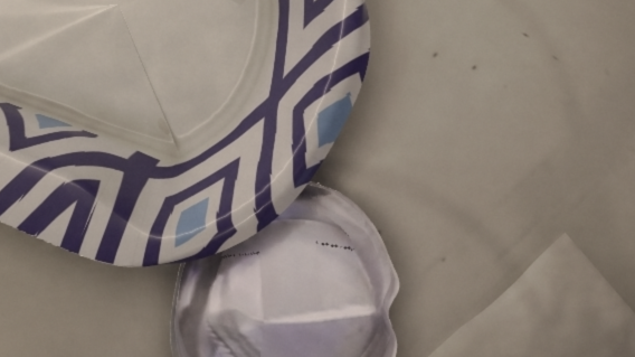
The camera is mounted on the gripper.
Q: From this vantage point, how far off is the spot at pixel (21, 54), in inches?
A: 9.4 inches
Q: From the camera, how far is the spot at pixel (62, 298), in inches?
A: 10.0 inches
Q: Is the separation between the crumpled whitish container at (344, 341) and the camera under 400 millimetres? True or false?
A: true
